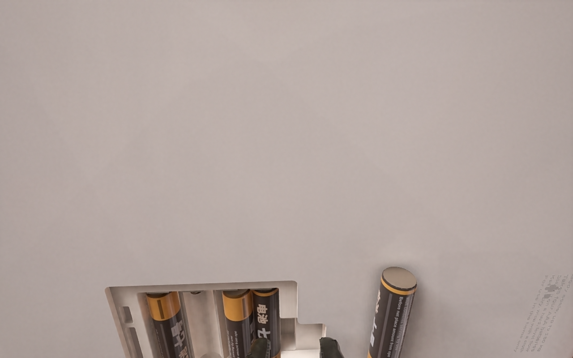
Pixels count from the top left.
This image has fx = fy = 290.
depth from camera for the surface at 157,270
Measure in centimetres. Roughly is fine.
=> about 9 cm
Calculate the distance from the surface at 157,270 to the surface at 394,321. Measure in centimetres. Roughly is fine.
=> about 7 cm
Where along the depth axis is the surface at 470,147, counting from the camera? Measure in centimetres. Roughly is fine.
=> about 8 cm
